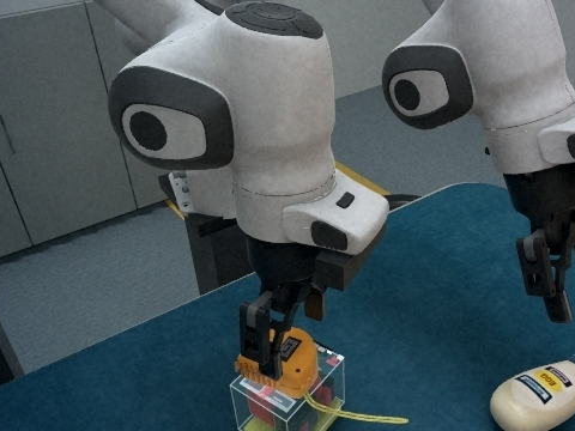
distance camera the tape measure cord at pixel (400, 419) 22.8 in
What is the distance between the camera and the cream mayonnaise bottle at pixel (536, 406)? 25.1 in
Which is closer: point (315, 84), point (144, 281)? point (315, 84)
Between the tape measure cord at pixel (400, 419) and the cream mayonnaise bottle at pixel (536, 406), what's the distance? 6.8 in
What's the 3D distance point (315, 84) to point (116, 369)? 21.1 in
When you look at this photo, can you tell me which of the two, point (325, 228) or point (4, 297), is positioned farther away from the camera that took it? point (4, 297)
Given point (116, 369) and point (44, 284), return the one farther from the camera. point (44, 284)
